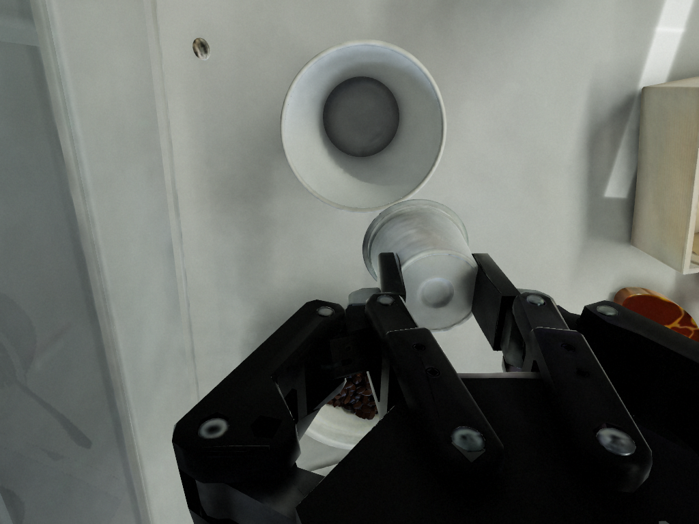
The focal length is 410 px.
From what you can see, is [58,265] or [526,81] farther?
[526,81]

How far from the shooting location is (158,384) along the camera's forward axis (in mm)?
358

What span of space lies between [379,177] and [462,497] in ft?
0.758

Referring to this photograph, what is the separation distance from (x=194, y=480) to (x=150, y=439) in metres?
0.318

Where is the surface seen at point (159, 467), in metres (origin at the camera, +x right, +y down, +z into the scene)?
(-0.174, 0.188, 0.372)

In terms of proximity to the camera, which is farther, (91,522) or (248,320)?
(248,320)

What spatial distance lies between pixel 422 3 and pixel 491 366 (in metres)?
0.332

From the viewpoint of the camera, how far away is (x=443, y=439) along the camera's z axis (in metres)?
0.071

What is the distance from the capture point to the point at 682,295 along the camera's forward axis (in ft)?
1.250

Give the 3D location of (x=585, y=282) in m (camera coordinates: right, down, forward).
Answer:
(0.220, 0.019, 0.378)

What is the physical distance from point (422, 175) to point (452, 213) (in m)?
0.048

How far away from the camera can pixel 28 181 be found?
0.692 ft

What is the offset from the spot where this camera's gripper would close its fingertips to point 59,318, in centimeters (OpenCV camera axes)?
(-20.6, 2.8, 7.0)

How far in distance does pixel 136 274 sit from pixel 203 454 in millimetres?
273

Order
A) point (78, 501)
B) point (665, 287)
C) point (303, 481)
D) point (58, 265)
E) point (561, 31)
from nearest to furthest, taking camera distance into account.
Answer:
point (303, 481)
point (58, 265)
point (78, 501)
point (561, 31)
point (665, 287)

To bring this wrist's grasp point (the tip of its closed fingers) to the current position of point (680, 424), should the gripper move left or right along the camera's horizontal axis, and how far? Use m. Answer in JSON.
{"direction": "right", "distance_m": 0.051}

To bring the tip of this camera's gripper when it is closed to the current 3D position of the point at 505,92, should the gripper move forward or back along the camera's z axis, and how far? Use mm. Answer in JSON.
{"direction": "forward", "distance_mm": 145}

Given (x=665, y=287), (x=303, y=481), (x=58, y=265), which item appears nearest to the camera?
(x=303, y=481)

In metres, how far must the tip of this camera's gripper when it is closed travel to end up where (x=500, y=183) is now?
0.210

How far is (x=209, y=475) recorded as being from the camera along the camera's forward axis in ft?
0.247

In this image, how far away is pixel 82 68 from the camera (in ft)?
0.771

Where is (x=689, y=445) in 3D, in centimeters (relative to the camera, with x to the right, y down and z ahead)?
(8.3, 4.5, 9.9)

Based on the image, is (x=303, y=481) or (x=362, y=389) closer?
(x=303, y=481)

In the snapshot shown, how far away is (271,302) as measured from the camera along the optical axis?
0.392m

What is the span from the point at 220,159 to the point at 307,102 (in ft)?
0.395

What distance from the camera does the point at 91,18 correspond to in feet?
0.787

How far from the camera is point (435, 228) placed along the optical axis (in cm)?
16.8
